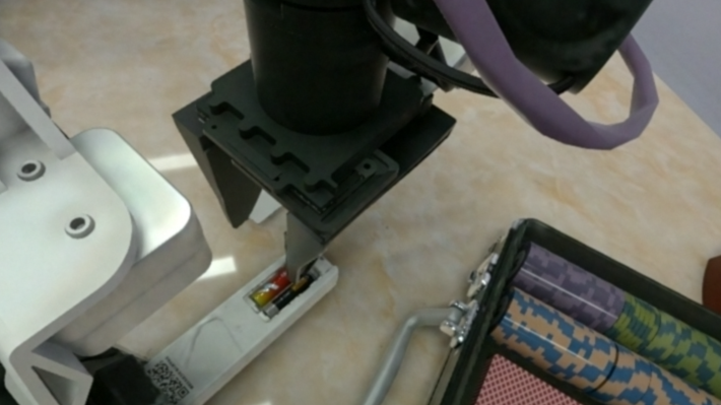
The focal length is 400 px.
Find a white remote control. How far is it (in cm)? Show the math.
Location: (213, 342)
Opposite edges: (225, 300), (264, 349)
Size in the image = sqrt((264 - 225)^2 + (349 - 300)^2) = 63 px
Actual size: about 3.8 cm
Depth = focal length * actual size / size in the image = 400 * 3.8 / 63 = 24.1 cm
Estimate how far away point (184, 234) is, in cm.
9.2
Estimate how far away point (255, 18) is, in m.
0.137
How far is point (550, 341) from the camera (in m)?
0.247
